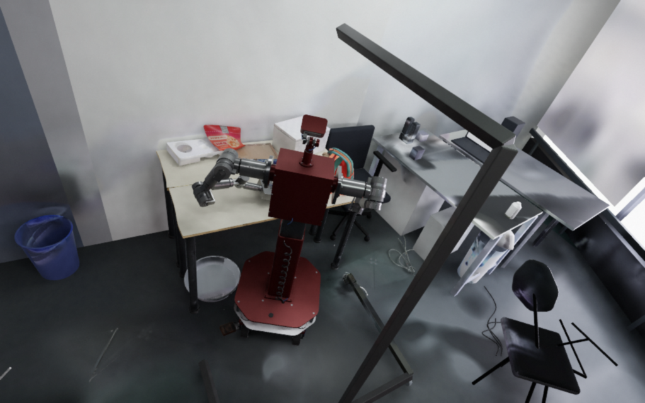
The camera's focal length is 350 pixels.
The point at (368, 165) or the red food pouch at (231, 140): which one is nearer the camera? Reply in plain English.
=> The red food pouch at (231, 140), it seems.
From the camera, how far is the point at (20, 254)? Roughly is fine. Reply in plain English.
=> About 8 feet from the camera.
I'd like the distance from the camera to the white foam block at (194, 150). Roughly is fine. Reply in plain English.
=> The white foam block at (194, 150) sits about 7 feet away.
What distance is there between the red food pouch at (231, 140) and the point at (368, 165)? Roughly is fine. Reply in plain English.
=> About 5 feet, straight-line.
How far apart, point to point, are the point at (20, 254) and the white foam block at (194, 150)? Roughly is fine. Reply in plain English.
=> My estimate is 4 feet.
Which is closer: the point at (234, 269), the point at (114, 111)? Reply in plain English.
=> The point at (114, 111) is nearer.
